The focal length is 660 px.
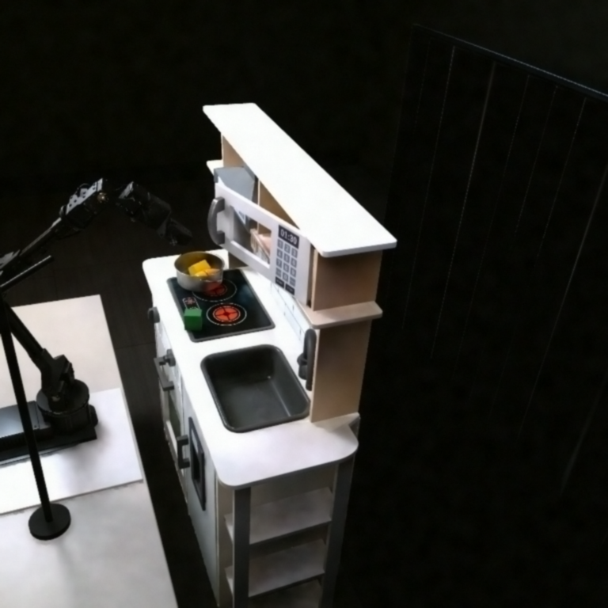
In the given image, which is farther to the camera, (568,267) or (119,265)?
(119,265)

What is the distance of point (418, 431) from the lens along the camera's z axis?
202.7 centimetres

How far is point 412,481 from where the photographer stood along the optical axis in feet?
6.097

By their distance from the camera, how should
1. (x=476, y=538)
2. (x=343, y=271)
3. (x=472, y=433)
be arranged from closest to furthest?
(x=343, y=271)
(x=476, y=538)
(x=472, y=433)

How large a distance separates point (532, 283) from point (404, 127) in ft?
2.481

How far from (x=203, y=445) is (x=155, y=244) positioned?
1778 mm

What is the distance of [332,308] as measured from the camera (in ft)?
3.611

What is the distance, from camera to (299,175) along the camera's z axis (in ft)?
3.999

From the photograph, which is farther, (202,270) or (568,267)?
(568,267)

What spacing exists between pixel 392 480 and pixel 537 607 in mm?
479

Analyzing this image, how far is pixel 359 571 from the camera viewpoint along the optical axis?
160.8 centimetres

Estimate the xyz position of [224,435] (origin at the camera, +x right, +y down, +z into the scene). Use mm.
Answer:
(-146, 242, 1205)

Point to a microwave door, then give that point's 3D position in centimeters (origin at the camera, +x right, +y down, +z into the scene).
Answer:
[261,246], at (-7.5, -10.2, 116.3)

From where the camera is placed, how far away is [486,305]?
2046mm

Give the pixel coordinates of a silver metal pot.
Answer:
(218, 264)

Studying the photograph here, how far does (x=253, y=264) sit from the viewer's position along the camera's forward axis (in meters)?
1.185

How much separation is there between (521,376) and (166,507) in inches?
42.60

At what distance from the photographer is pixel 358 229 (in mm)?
1046

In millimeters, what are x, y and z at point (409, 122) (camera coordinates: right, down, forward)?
(358, -615, 2225)
